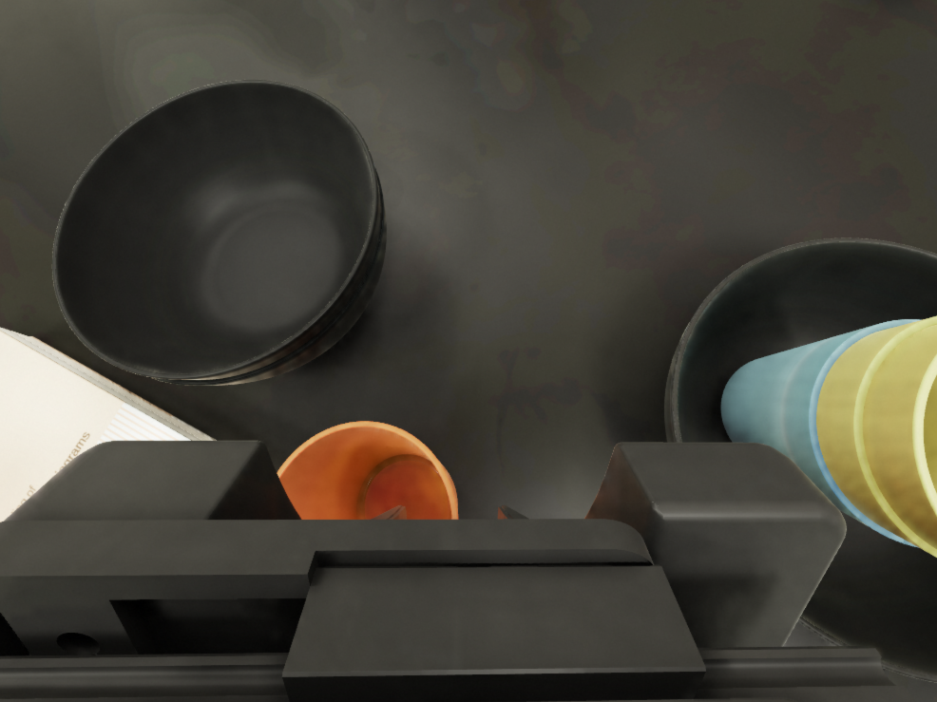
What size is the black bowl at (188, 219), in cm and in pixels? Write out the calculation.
True size ≈ 17.3 cm
Edges: (67, 322), (366, 143)
Size in pixels = √((366 - 67)² + (322 - 143)²) = 348 px
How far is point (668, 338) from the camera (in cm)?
26.0
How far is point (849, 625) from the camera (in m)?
0.175
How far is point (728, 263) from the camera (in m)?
0.271
